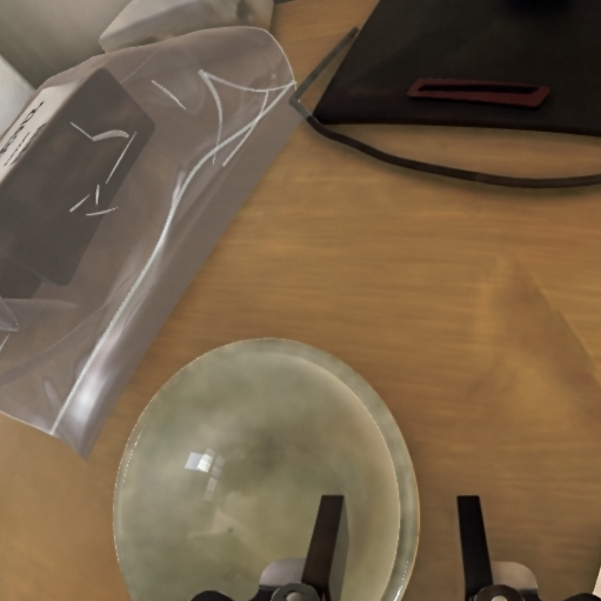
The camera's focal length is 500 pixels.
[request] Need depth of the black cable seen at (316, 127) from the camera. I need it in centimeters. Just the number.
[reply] 31.0
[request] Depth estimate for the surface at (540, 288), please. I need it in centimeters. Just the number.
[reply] 21.3
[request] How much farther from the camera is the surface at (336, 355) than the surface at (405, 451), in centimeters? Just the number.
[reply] 9.7
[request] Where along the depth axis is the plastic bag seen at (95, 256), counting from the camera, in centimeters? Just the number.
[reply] 28.7
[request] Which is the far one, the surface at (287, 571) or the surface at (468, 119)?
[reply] surface at (468, 119)
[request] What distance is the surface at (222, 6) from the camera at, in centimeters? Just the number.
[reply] 39.2
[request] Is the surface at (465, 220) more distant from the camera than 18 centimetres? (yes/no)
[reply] Yes.
